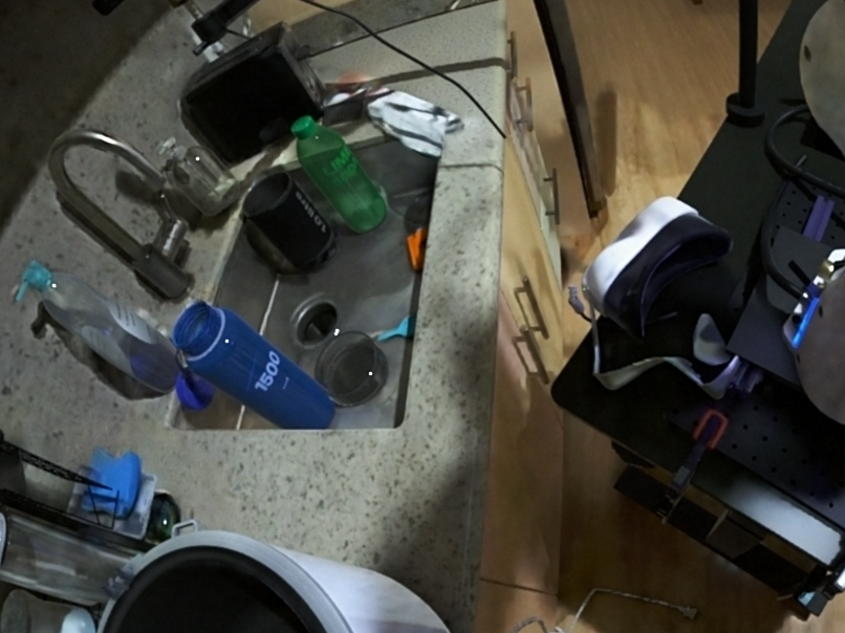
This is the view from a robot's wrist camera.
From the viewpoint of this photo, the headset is 56 cm away.
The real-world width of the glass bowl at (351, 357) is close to 11 cm.
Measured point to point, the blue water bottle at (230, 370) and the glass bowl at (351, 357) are 26 cm apart.
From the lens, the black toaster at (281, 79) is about 83 cm away.
